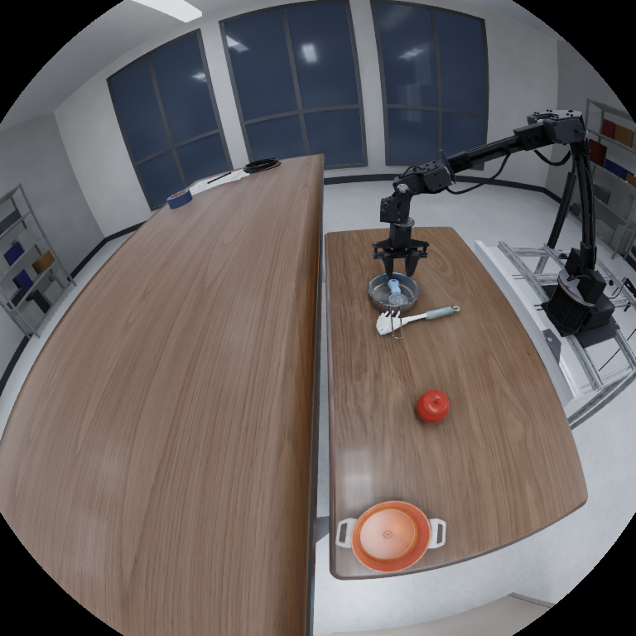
The depth gap between the orange pot at pixel [400, 537] and the farther silver metal saucepan at pixel [406, 285] is 283 millimeters.
The picture puts the surface at [179, 432] at a depth of 243 millimeters.
The distance between the camera and the surface at [282, 191] comes out to 740 millimeters.
The surface at [340, 282] has a depth from the camera of 535 millimeters.
Out of the surface at [272, 421] and the surface at [415, 359], the one further from the camera is the surface at [415, 359].
